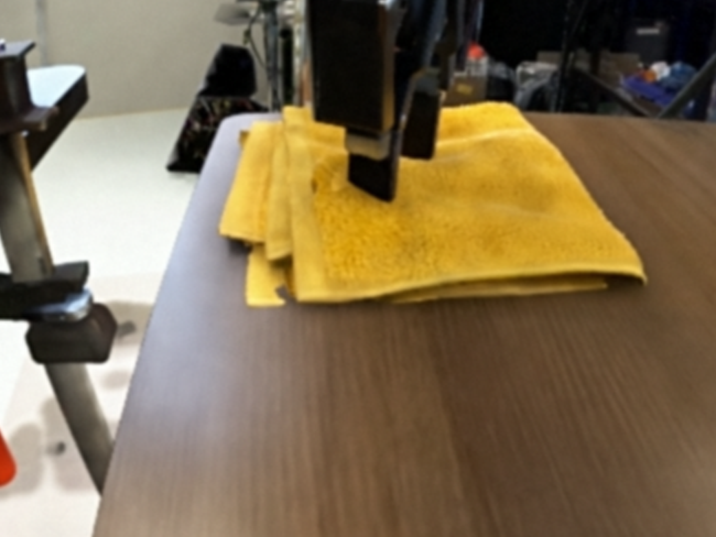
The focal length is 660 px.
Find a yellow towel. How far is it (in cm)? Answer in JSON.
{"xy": [445, 228], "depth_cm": 28.5}
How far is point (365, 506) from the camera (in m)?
0.175
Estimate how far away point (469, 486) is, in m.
0.184
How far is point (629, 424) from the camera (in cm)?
20.9
